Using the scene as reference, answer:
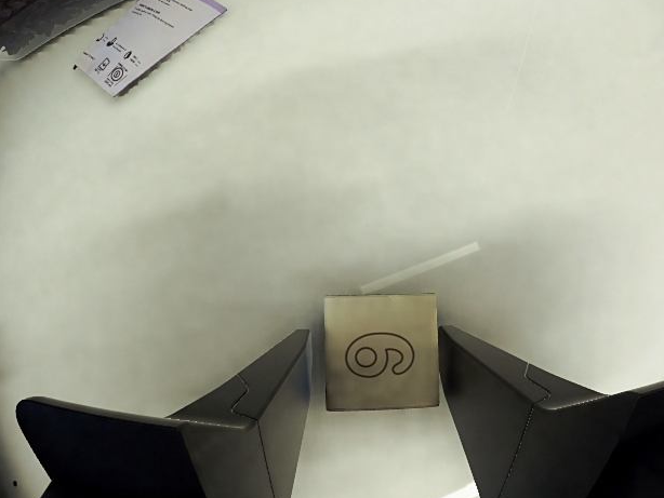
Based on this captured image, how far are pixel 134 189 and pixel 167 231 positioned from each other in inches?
1.07

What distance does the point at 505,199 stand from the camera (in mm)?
134

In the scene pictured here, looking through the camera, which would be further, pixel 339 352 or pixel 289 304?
pixel 289 304

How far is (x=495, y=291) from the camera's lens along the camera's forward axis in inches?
4.89

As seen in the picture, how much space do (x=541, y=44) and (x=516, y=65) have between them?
2.9 centimetres

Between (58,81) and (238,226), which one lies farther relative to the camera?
(58,81)

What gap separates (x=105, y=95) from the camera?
0.515 ft

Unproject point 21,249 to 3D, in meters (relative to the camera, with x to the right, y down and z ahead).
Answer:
(-0.151, -0.002, 0.137)

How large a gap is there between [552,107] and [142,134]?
0.190 meters

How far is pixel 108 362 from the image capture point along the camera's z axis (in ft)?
0.400

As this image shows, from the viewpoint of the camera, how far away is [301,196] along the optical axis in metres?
0.136

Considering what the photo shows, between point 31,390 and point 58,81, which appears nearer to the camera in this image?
point 31,390

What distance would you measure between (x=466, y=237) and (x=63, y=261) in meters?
0.168

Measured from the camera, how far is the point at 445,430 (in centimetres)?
11.2

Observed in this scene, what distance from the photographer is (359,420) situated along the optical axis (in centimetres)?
11.5

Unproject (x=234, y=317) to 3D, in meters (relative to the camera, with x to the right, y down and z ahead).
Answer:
(-0.034, 0.024, 0.125)

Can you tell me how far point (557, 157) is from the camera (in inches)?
5.44
